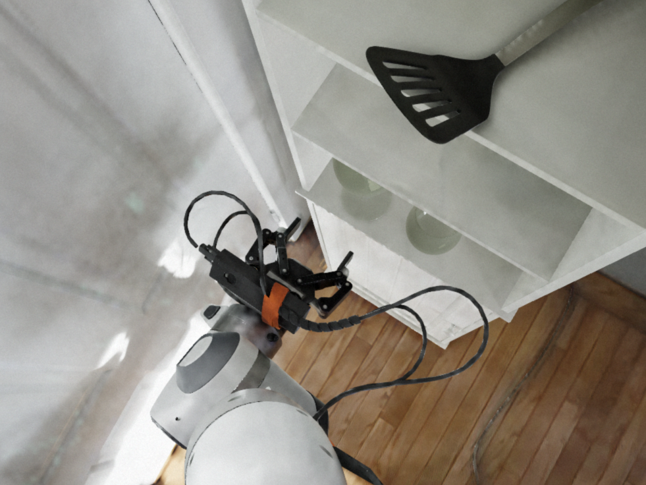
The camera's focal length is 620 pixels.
Check which of the point at [397, 191] and the point at [360, 14] is farther from the camera.

the point at [397, 191]

Check which of the point at [351, 0] and the point at [235, 221] is farther from the camera.

the point at [235, 221]

Check which of the point at [627, 176] and the point at [66, 389] is farther from the camera.

the point at [66, 389]

